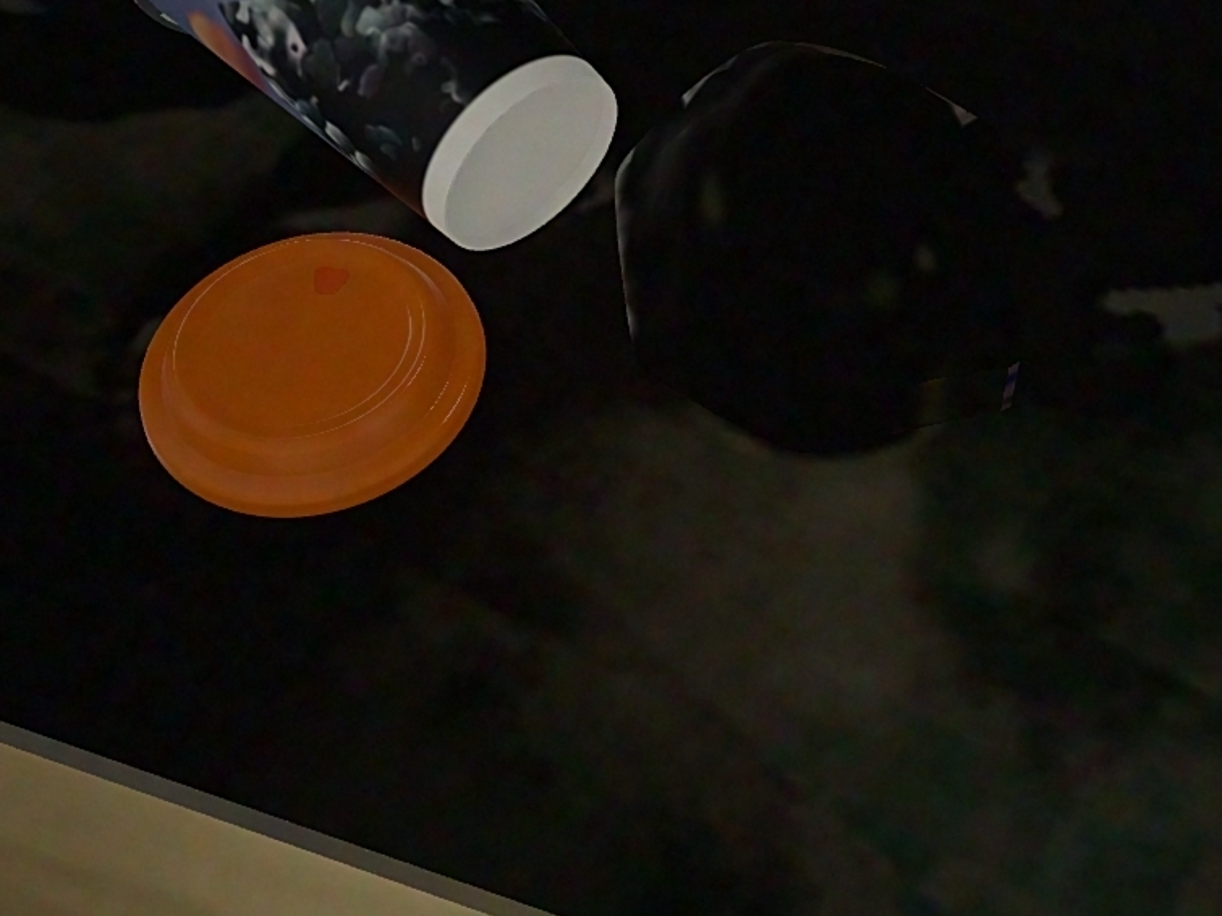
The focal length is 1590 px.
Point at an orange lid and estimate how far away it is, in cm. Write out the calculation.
Pixel: (395, 353)
Edges: (145, 430), (480, 318)
Apparent span = √((480 - 145)² + (430 - 318)²) = 353 px
Real span ≈ 8.9 cm
Distance from the camera = focal length · real span / apparent span = 1590 · 8.9 / 353 = 40.1 cm
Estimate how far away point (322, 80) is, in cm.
42.4
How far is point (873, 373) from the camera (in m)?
0.405
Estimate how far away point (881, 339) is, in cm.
40.2
